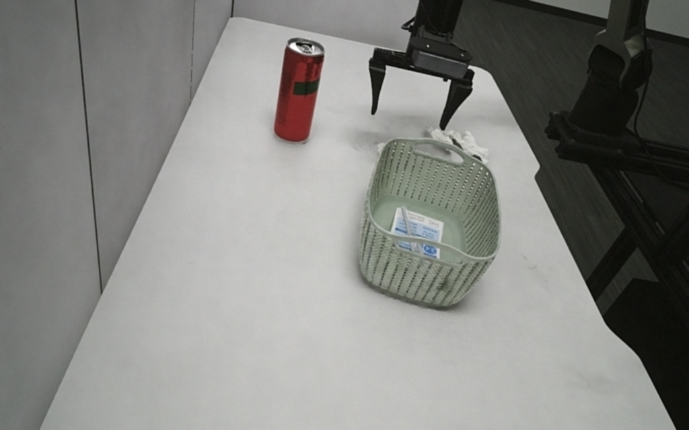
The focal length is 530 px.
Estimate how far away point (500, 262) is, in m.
0.702
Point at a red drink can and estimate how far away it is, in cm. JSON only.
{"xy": [287, 124], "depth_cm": 78.9}
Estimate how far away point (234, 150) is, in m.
0.769
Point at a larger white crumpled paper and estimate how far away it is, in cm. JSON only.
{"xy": [467, 143], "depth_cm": 90.0}
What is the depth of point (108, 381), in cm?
46.0
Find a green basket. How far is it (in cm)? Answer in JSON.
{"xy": [477, 253], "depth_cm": 65.0}
